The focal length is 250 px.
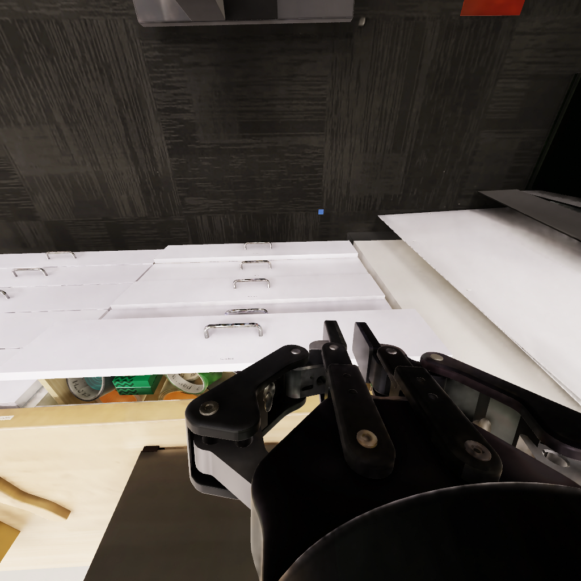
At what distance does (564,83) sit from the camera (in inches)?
35.27

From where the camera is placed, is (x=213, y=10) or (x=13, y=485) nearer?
(x=13, y=485)

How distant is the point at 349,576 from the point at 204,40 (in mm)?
1182

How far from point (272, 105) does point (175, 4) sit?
0.355m

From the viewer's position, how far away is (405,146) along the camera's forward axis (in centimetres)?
98.2

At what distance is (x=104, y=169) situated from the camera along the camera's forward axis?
98.3cm

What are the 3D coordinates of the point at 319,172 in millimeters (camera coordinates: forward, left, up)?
(1019, -119, 492)

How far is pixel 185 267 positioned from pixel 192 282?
0.135m

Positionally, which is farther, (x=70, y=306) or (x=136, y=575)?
(x=70, y=306)

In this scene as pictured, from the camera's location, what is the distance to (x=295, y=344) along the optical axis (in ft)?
1.463

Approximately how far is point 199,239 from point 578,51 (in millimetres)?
1572

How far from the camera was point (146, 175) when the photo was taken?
1.000m

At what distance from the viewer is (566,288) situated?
0.640 metres

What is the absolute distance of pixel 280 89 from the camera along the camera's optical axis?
34.35 inches

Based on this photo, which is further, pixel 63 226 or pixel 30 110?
pixel 63 226

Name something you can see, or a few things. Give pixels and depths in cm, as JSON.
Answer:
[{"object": "wooden stick", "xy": [24, 502], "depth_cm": 51.2}]

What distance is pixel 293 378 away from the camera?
0.111m

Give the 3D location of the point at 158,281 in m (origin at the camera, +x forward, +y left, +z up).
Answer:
(0.789, 0.426, 0.030)
